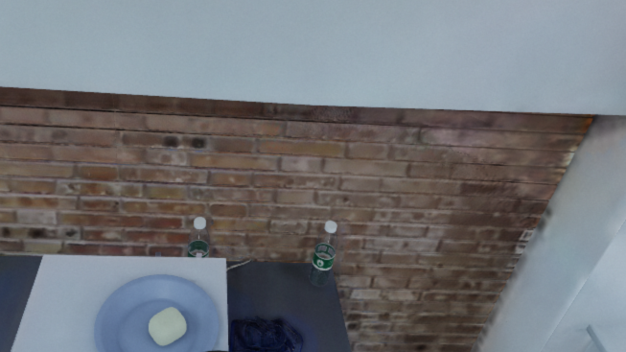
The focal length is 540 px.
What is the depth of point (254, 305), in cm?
158.7
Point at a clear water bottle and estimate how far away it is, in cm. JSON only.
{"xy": [323, 272], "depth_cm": 162.3}
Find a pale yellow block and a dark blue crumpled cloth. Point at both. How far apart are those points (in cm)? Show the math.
Pale yellow block: pixel (163, 334), depth ~ 115.5 cm
Dark blue crumpled cloth: pixel (259, 349), depth ~ 145.8 cm
Offset across the image ~ 26.9 cm
Depth offset = 145.8 - 115.5 = 30.3 cm
Total distance = sqrt(offset across the image**2 + depth offset**2) = sqrt(26.9**2 + 30.3**2) = 40.5 cm
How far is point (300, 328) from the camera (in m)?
1.536
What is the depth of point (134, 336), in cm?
118.1
